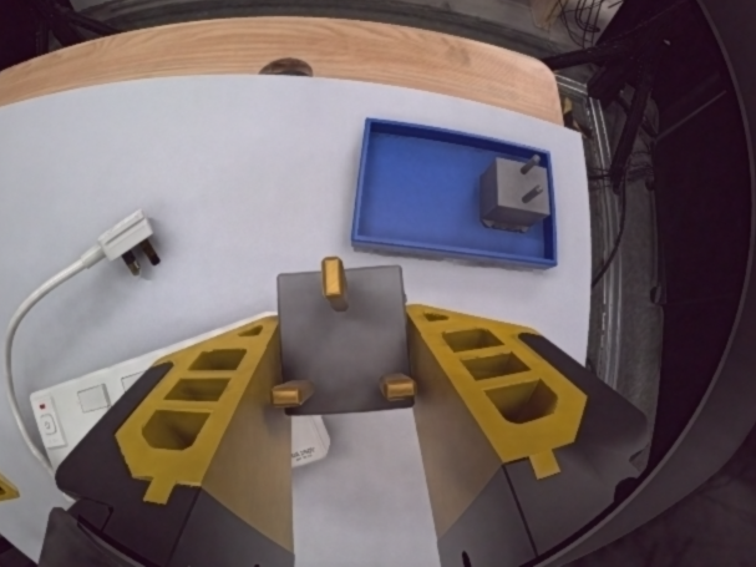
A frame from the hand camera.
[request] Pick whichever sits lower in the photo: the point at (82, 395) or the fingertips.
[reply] the point at (82, 395)
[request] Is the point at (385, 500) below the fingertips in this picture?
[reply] yes
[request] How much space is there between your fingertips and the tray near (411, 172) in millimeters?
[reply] 147 mm
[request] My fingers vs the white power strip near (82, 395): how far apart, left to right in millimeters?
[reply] left 174 mm
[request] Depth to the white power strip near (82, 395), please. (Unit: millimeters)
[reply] 159 mm
